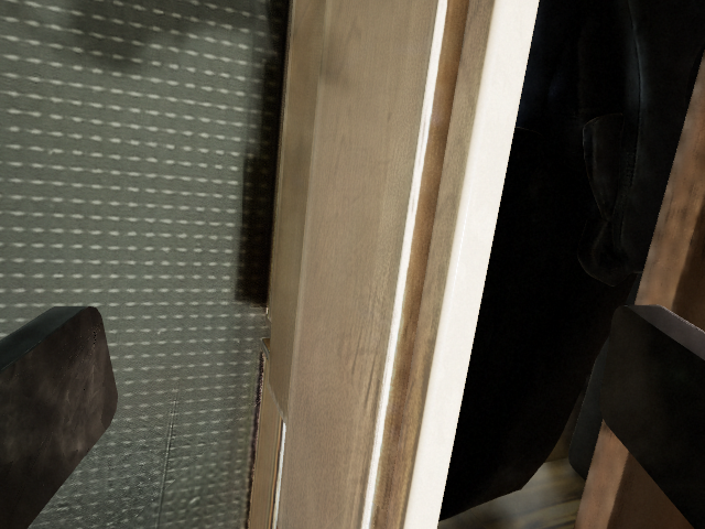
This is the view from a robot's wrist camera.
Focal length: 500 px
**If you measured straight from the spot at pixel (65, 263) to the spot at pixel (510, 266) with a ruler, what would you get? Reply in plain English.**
roughly 746mm

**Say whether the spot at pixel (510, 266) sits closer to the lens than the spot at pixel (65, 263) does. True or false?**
True.

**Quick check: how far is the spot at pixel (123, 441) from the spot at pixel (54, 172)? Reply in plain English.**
About 509mm apart.

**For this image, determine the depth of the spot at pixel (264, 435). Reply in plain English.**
962mm or so.

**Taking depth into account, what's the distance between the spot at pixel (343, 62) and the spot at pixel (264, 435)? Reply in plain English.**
Around 806mm, point to point.

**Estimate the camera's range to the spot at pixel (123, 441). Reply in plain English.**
It's 944mm away.

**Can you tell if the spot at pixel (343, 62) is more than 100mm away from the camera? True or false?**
True.

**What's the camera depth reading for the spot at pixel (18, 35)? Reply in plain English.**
That's 717mm.

